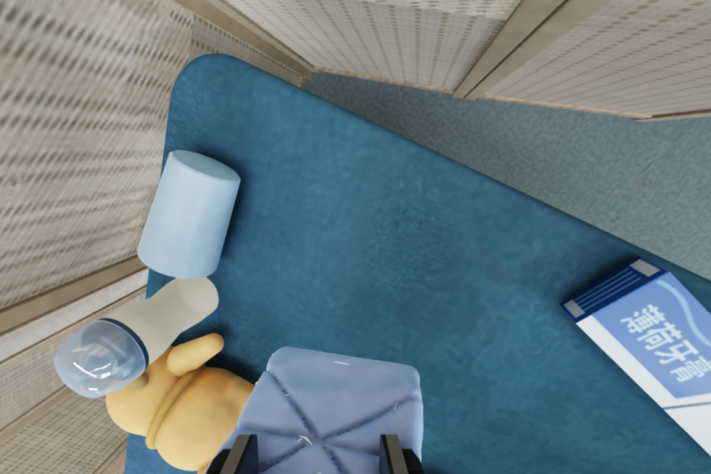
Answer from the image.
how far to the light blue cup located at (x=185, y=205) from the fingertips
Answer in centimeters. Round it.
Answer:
21 cm
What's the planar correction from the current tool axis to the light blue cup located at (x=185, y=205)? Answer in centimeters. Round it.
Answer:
12 cm left / 11 cm up
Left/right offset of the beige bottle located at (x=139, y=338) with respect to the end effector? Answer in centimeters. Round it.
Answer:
16 cm left
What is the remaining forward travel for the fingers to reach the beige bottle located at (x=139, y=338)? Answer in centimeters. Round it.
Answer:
12 cm
